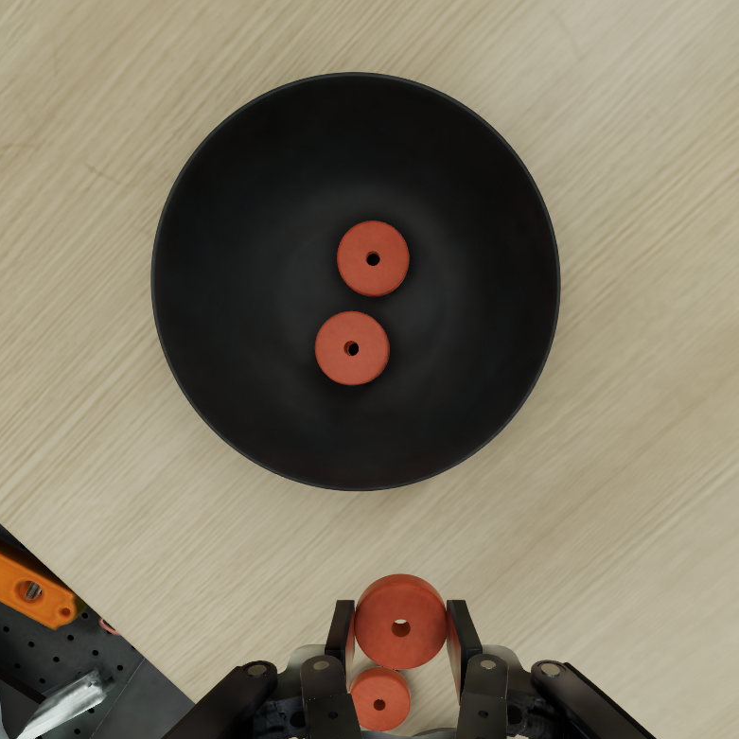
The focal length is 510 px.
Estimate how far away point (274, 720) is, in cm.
15.1
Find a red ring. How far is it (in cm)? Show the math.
Location: (419, 644)
Opposite edges: (400, 573), (400, 669)
Span in the image = 669 − 573 = 96 px
Real span ≈ 3.8 cm
Distance from the camera = focal length × real span / span in the image = 510 × 3.8 / 96 = 20.2 cm
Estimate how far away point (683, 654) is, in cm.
30.5
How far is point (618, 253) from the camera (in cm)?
27.4
